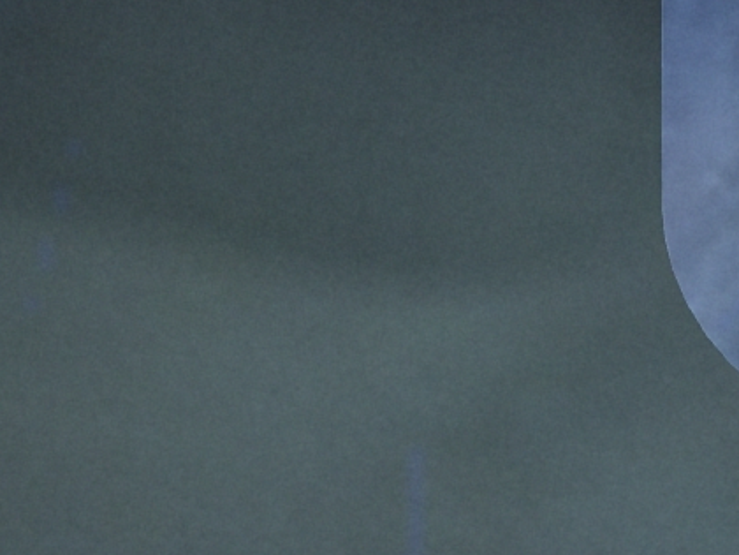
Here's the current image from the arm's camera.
**Tell me the distance from the camera to point (424, 333).**
67.0 cm

**Tell me the distance from the camera to point (229, 504).**
62.3 cm

**Tell me the distance from the camera to point (203, 381).**
63.8 cm

**Tell me the distance from the camera to point (708, 249).**
13.2 cm

